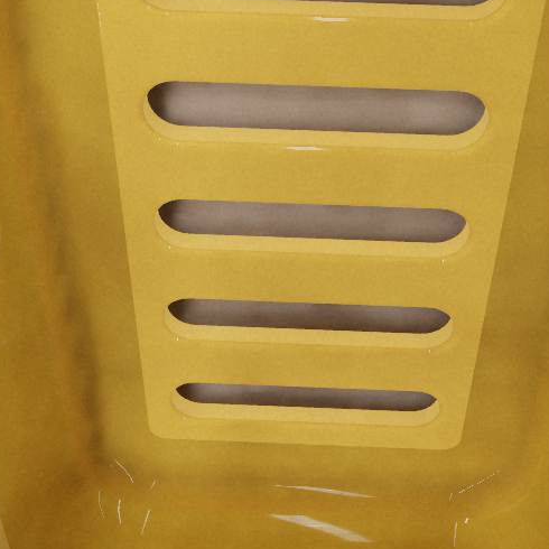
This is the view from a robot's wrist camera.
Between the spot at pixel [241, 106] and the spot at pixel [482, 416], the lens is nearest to the spot at pixel [241, 106].
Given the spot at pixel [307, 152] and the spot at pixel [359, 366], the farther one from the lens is the spot at pixel [359, 366].
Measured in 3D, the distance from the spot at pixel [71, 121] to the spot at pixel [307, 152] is 0.028m.
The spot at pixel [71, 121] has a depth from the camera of 0.132m.
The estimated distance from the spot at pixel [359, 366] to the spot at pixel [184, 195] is 0.038m.
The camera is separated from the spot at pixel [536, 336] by 0.152m.
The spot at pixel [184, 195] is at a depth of 0.139m.
